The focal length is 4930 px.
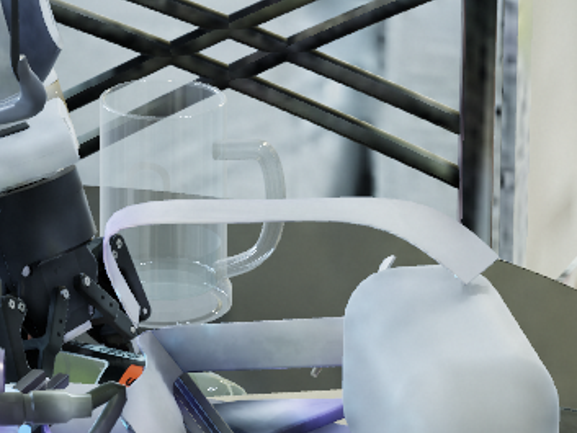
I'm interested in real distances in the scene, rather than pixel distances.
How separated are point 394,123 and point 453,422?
2.619 metres

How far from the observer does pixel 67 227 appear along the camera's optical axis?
3.046m

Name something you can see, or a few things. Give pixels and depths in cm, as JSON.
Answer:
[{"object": "headset", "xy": [435, 430], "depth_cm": 228.6}]

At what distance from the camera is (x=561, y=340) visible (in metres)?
3.305

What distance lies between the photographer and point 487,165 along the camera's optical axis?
4085 millimetres

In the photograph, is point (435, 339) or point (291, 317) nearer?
point (435, 339)

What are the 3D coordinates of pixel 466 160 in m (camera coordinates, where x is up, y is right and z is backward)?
(0.046, 0.147, -4.082)

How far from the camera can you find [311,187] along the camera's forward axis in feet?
16.245

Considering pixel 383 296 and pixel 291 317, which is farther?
pixel 291 317

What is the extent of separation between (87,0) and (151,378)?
258.0cm

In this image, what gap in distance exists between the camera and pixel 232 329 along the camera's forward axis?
2468 millimetres

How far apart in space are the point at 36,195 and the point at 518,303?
464 mm

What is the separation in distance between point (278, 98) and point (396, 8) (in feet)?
0.407

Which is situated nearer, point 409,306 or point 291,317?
point 409,306

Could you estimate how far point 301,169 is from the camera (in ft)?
16.236

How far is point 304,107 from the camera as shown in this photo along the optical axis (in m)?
4.082

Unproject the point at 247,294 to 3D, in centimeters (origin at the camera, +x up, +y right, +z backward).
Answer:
(-5.4, -2.8, -338.3)

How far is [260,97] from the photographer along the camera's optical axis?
4.078 m
